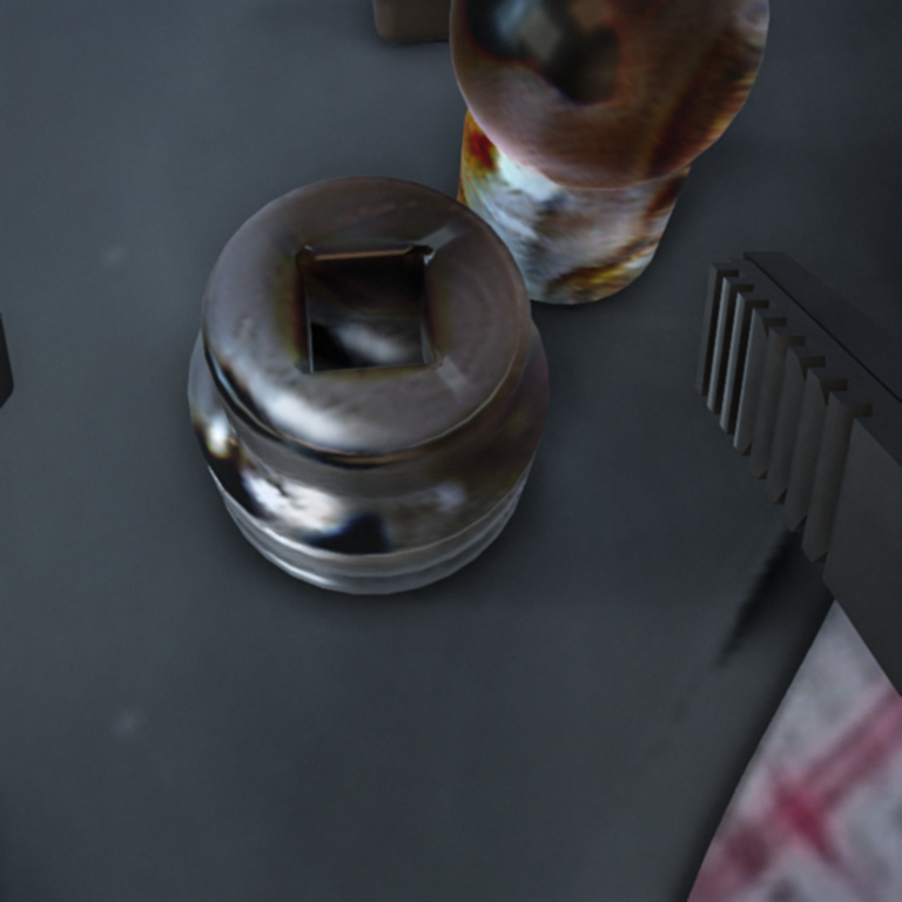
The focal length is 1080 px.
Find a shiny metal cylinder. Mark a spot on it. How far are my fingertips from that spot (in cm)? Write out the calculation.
Where the fingertips would meet: at (363, 324), depth ~ 9.8 cm
Shiny metal cylinder: at (323, 455), depth ~ 10.7 cm
Ahead = object depth - fingertip depth = 10.7 - 9.8 = 0.9 cm
Right of the fingertips ~ -0.5 cm
Down from the fingertips ~ 1.2 cm
Total distance = sqrt(ahead**2 + right**2 + down**2) = sqrt(0.9**2 + (-0.5)**2 + 1.2**2) = 1.6 cm
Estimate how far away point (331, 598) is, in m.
0.140
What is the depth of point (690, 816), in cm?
13.3
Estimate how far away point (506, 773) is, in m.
0.133
